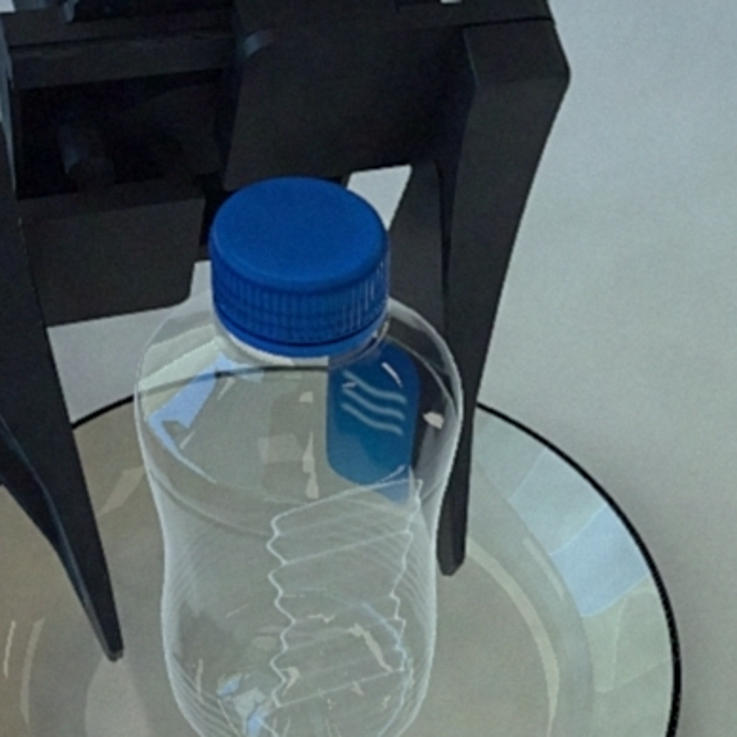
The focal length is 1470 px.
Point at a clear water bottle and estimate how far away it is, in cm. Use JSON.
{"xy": [251, 467], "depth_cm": 26.9}
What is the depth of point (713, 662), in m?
0.407
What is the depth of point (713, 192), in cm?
54.2
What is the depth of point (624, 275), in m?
0.506
